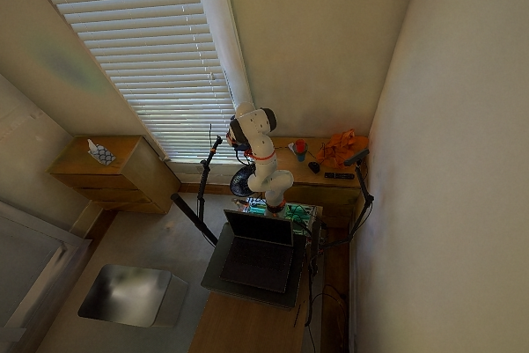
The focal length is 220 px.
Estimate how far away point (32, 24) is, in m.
1.422
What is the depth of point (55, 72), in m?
1.699
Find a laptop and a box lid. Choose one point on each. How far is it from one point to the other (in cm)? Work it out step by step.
Laptop: at (257, 255), depth ≈ 118.5 cm
Box lid: at (135, 294), depth ≈ 172.7 cm
Offset across the image ≈ 111.3 cm
Depth offset = 172.7 − 118.5 = 54.2 cm
Straight-line distance = √(offset across the image² + depth offset²) = √(111.3² + 54.2²) = 123.8 cm
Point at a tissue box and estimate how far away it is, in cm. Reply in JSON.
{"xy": [100, 158], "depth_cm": 187.6}
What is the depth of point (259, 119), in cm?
95.5
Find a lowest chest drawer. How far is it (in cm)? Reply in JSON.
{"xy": [145, 206], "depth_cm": 239.1}
